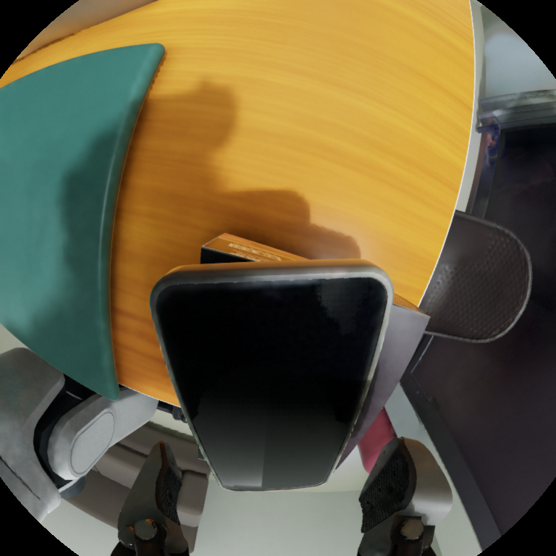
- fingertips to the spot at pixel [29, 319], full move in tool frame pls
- 27.5 centimetres left; 1.0 centimetres up; 6.8 centimetres forward
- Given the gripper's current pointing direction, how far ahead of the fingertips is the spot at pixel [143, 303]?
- roughly 8.4 centimetres
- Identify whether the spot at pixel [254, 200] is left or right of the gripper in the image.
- left
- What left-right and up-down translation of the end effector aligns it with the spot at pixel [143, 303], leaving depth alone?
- 10.3 centimetres left; 3.2 centimetres up
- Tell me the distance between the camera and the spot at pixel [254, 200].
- roughly 13.9 centimetres
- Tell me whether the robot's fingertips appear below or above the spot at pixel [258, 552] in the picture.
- above
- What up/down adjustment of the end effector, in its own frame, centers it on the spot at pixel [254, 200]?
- 10.3 centimetres up
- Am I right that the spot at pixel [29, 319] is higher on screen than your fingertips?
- yes
